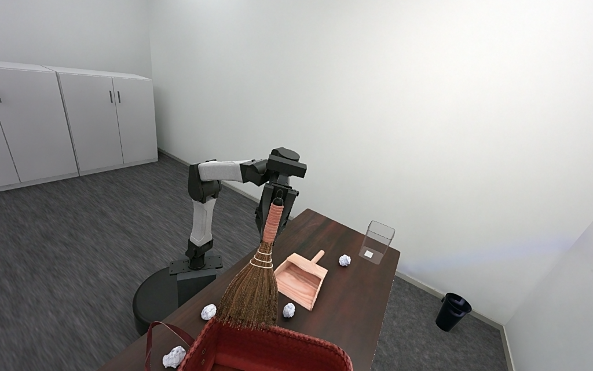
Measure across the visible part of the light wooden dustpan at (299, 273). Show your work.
Actual span ≈ 18.4 cm
Edges: (279, 265), (321, 282)
Span in pixels = √((321 - 279)² + (282 - 265)²) = 45 px
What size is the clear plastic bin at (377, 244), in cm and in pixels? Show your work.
Actual span ≈ 19.8 cm
Edges: (366, 260), (384, 224)
Span in pixels = √((384 - 366)² + (260 - 224)²) = 40 px
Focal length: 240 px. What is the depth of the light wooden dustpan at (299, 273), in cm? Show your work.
Distance from the camera = focal length · actual span / span in pixels = 240 · 18.4 / 45 = 98.1 cm
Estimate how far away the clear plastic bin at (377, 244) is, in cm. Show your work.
Distance from the camera = focal length · actual span / span in pixels = 240 · 19.8 / 40 = 118.8 cm
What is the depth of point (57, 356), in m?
1.205
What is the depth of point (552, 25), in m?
1.301
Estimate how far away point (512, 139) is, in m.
1.514
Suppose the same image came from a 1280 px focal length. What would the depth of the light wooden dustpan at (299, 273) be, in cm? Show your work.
Distance from the camera = focal length · actual span / span in pixels = 1280 · 18.4 / 45 = 523.4 cm
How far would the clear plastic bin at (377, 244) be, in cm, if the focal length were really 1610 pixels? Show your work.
Distance from the camera = focal length · actual span / span in pixels = 1610 · 19.8 / 40 = 797.0 cm
